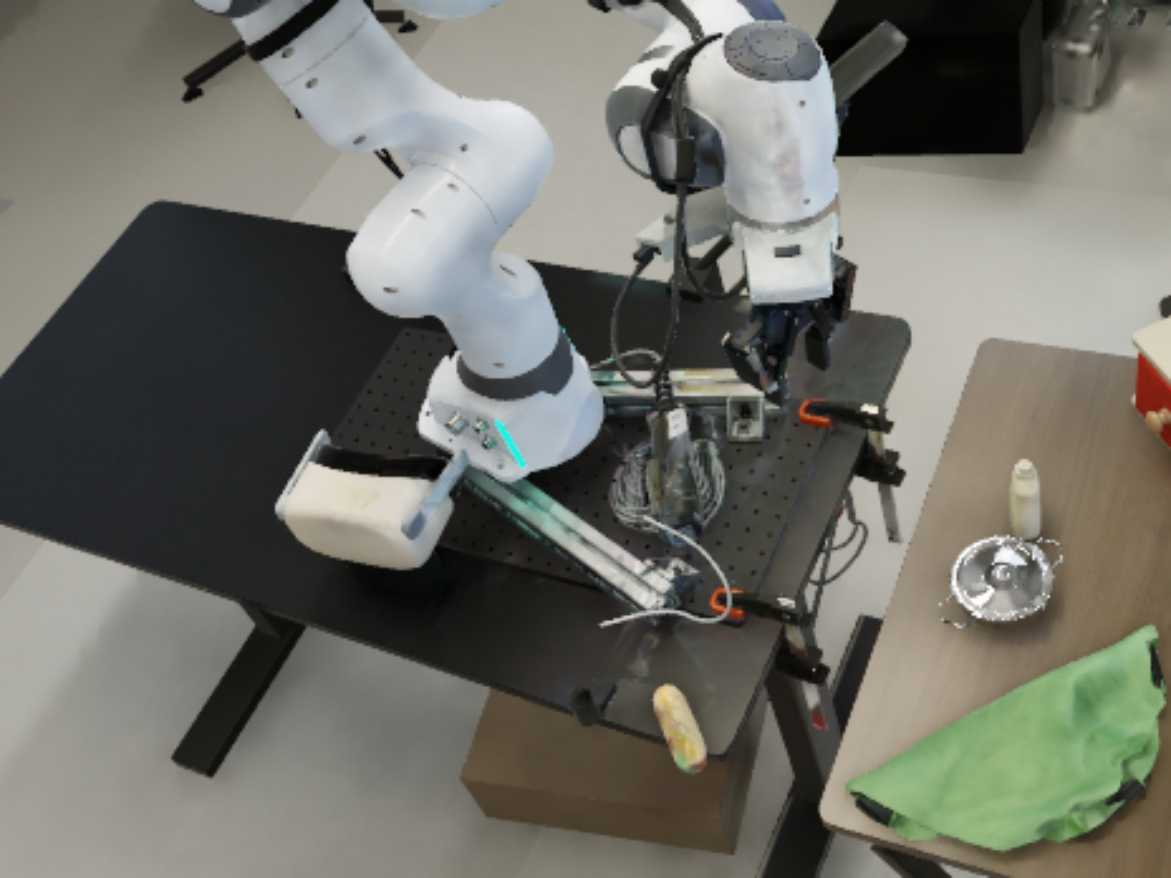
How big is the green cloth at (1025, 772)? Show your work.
Physical size ≈ 28.1 cm
Opposite edges: (898, 836), (1165, 703)
Size in the image = √((1165 - 898)² + (836 - 703)²) = 298 px
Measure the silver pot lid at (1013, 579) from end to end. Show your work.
Physical size ≈ 9.7 cm
Opposite edges: (952, 579), (1052, 579)
Size in the image = 1052 - 952 = 100 px
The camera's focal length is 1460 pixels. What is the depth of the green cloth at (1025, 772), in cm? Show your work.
Distance from the camera = focal length × physical size / size in the image = 1460 × 28.1 / 298 = 137.7 cm
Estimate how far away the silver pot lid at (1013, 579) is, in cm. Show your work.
Distance from the camera = focal length × physical size / size in the image = 1460 × 9.7 / 100 = 141.6 cm
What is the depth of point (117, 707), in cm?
257.9
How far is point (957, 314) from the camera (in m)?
2.694
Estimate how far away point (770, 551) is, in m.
1.566
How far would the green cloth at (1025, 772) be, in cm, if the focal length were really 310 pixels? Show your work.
Distance from the camera = focal length × physical size / size in the image = 310 × 28.1 / 298 = 29.2 cm
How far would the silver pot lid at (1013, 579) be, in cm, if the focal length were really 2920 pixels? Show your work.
Distance from the camera = focal length × physical size / size in the image = 2920 × 9.7 / 100 = 283.2 cm
